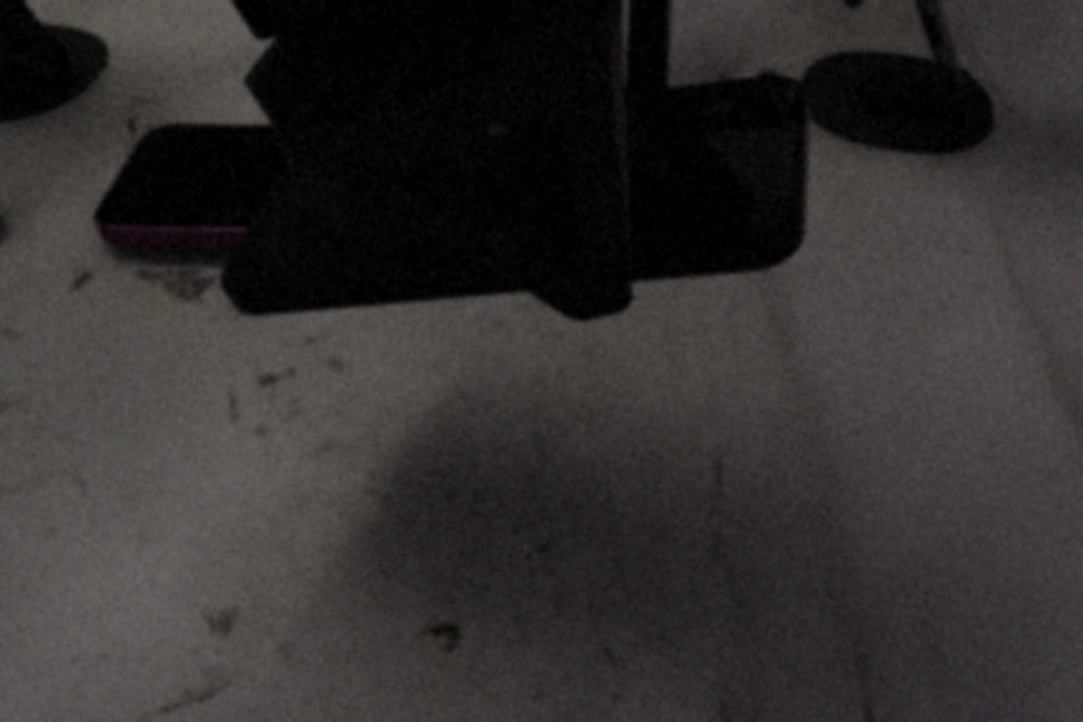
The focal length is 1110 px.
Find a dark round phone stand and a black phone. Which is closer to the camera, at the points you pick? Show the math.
Dark round phone stand: pixel (946, 116), depth ≈ 47.2 cm
Black phone: pixel (683, 219), depth ≈ 25.1 cm
Compare the depths: 25.1 < 47.2
Answer: black phone
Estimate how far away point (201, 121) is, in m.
0.447
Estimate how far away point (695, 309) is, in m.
0.376
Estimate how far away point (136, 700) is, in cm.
26.2
